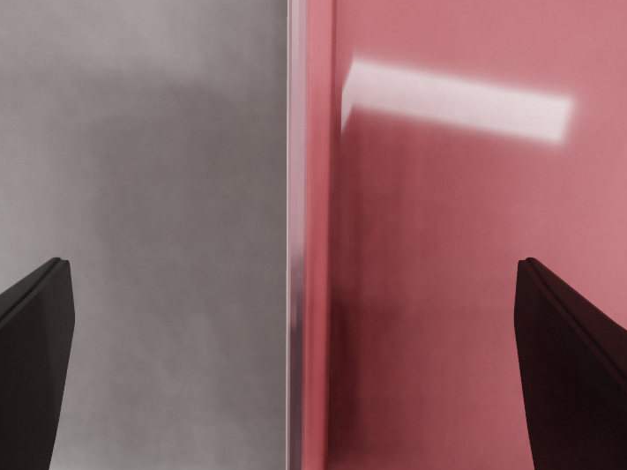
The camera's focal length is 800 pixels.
<question>the depth at the spot at (34, 163)? Use metres.</question>
<answer>roughly 0.211 meters</answer>
<question>Assess if the spot at (134, 7) is at a larger distance from the camera than the spot at (600, 428).</question>
<answer>yes</answer>
<question>how far away is the spot at (233, 286) from the camera in this shot
Use metres.</question>
<answer>roughly 0.222 meters</answer>
<question>Is the spot at (435, 363) nearer than 0.5 meters to the camera or not?</question>
<answer>yes</answer>
<question>What's the distance to the spot at (242, 79) from the camera position? Use metres.</question>
<answer>roughly 0.205 meters</answer>
<question>Please tell me the depth of the spot at (588, 431) as seen from the camera. Use metres.</question>
<answer>roughly 0.102 meters</answer>
<question>Estimate, in the real 3D scene, the distance from the spot at (242, 79) to the spot at (134, 7). Use metres.</question>
<answer>roughly 0.032 meters</answer>
